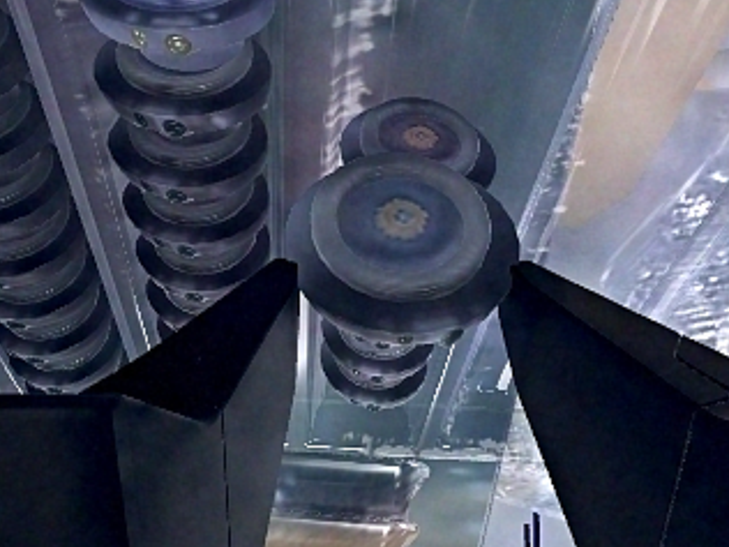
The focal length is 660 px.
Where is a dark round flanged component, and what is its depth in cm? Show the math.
Location: (377, 218)
Endpoints: (327, 175), (477, 325)
Size in pixels = sqrt((477 - 327)^2 + (325 - 175)^2) = 212 px
Physical size: about 3.5 cm
Depth = focal length * physical size / size in pixels = 660 * 3.5 / 212 = 10.9 cm
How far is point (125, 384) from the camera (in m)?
0.064
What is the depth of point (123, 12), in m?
0.123
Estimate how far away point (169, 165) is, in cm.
15.3
